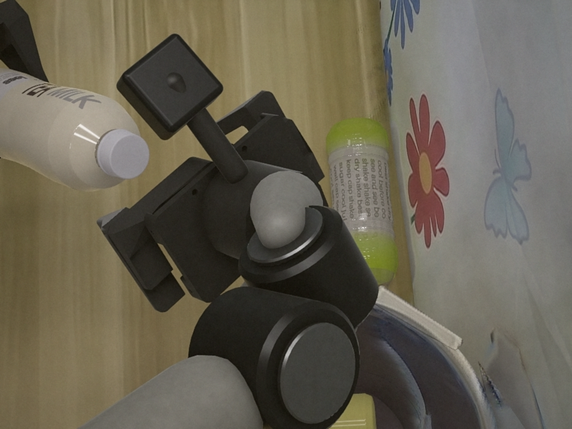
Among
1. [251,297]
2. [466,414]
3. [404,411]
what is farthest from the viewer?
[404,411]

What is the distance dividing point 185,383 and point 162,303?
0.638 feet

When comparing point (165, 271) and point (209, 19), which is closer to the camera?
point (165, 271)

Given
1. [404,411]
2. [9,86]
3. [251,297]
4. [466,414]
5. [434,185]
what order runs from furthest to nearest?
[434,185] > [404,411] > [466,414] > [9,86] > [251,297]

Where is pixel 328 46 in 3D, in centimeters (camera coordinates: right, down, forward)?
(4.7, -18.6, 135.2)

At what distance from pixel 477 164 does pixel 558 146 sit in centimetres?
19.3

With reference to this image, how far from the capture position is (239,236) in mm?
662

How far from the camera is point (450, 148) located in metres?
1.097

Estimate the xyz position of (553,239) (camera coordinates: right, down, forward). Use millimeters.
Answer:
(188, 18, 861)

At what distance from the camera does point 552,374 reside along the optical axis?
2.972ft

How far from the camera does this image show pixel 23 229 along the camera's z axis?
1.224 m

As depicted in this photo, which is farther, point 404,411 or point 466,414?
point 404,411

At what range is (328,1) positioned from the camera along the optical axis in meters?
1.373

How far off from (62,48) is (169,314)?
12.46 inches

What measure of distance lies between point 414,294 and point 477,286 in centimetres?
21.2

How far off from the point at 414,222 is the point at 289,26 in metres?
0.275

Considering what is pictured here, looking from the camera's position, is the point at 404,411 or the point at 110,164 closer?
the point at 110,164

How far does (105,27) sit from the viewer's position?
1322mm

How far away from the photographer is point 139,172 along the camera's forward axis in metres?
0.791

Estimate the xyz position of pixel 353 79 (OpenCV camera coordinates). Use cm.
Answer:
(7.4, -14.8, 134.0)

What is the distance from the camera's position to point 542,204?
875 mm

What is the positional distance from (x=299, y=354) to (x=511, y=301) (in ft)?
1.508

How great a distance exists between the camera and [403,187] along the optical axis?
128.0 centimetres
